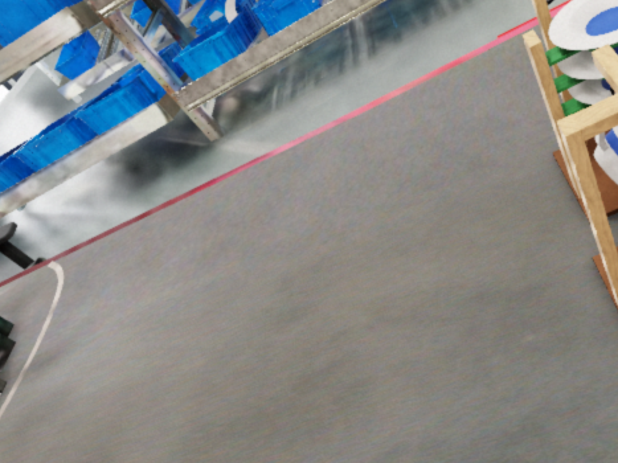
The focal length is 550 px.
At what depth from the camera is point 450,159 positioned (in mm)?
852

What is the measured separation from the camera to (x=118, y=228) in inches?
54.90

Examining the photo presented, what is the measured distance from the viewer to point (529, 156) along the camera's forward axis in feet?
2.45

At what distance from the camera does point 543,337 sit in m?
0.54

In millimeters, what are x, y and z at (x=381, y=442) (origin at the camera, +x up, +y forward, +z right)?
(-228, 576, 81)

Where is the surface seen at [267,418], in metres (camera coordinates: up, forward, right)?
(-0.236, 0.705, -0.045)

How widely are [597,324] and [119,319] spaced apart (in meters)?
0.86

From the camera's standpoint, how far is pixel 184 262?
1.11 metres

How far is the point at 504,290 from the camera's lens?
2.016 feet

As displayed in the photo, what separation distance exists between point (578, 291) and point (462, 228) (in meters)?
0.21

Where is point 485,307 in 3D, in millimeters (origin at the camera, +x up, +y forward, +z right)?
(-88, 615, 208)

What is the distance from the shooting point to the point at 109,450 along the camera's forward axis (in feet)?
2.79

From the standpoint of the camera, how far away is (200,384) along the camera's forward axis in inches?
32.78

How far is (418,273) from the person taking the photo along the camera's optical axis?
721mm
